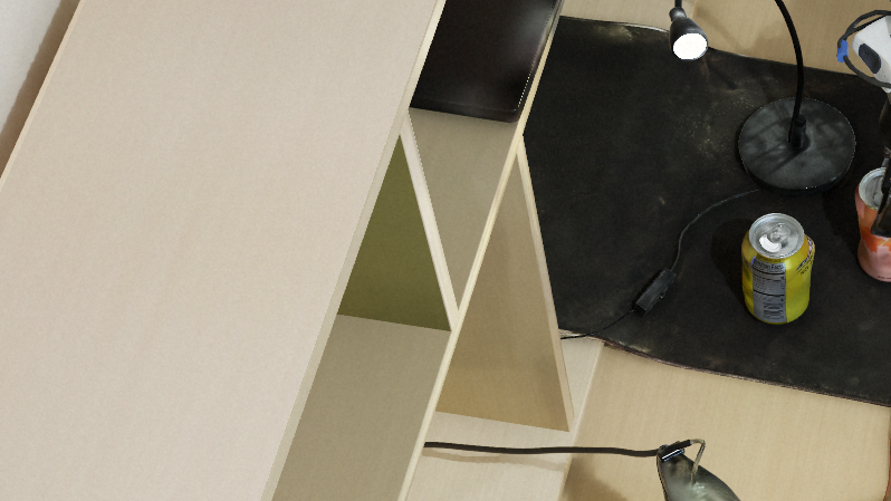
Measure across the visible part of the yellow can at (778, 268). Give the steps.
True size ≈ 6.8 cm
Opposite edges: (742, 268), (811, 268)
Size in the image = 811 − 742 = 69 px
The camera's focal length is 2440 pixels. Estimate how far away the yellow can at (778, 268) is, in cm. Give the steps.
Distance from the camera = focal length × true size / size in the image = 2440 × 6.8 / 69 = 240.5 cm
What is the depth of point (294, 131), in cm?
166.0
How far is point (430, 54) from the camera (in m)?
2.02
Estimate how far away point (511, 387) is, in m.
2.34
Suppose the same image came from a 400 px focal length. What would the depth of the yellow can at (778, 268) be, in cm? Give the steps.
Distance from the camera = focal length × true size / size in the image = 400 × 6.8 / 69 = 39.4 cm
